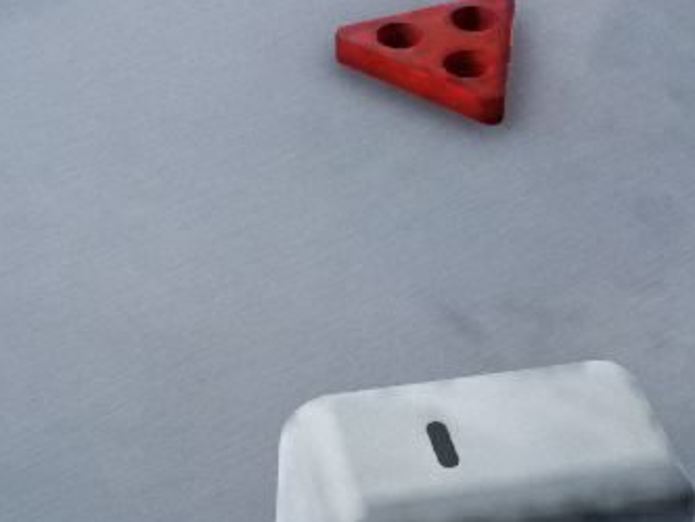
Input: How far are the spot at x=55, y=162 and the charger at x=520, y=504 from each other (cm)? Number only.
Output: 23.3
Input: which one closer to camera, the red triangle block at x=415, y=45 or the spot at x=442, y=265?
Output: spot at x=442, y=265
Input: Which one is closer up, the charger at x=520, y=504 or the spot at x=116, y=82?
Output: charger at x=520, y=504
